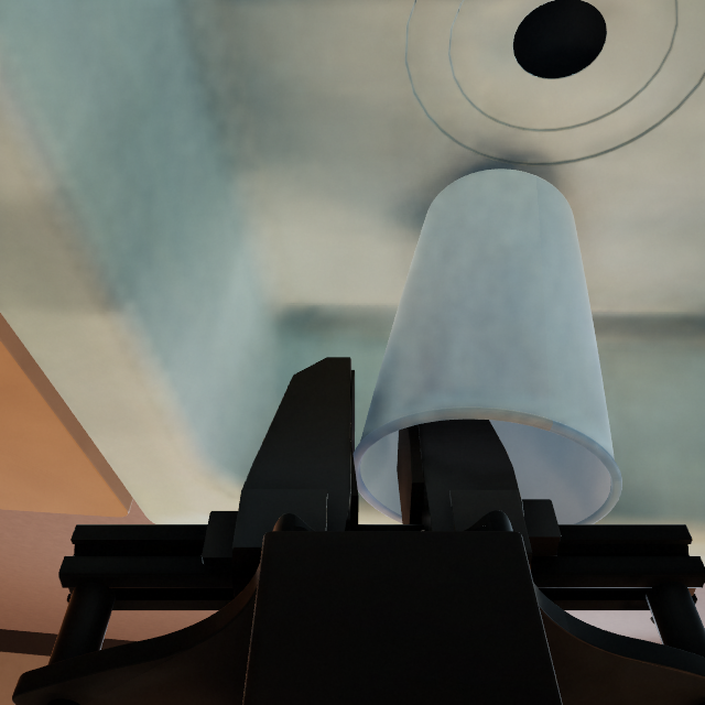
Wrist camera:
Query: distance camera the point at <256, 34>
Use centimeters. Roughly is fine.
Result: 16 centimeters
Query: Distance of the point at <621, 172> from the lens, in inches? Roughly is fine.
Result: 7 inches
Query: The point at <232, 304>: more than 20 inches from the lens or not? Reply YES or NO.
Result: NO
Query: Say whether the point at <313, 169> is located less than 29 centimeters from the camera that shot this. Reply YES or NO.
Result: YES
